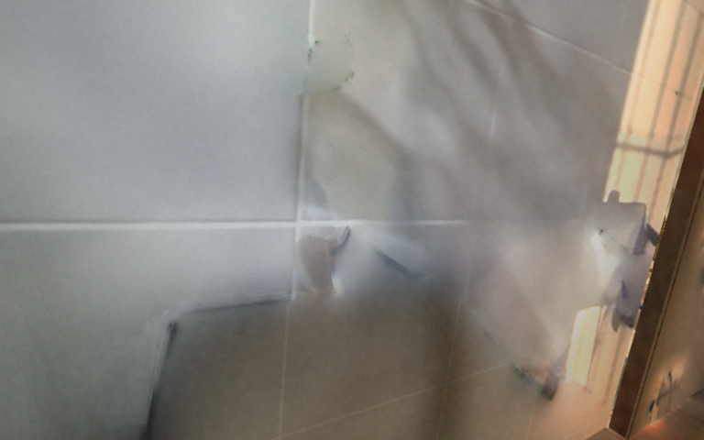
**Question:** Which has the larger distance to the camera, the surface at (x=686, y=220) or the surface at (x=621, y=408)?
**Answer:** the surface at (x=621, y=408)

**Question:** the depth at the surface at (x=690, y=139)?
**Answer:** 99.6 cm

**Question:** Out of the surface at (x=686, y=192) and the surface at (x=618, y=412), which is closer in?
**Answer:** the surface at (x=686, y=192)

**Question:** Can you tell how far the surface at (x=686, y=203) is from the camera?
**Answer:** 100.5 cm

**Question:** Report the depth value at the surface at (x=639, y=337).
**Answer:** 110.8 cm

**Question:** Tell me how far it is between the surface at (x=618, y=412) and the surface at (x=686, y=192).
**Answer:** 81.5 cm

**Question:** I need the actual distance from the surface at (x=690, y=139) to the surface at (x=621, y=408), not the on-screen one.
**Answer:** 95.7 cm

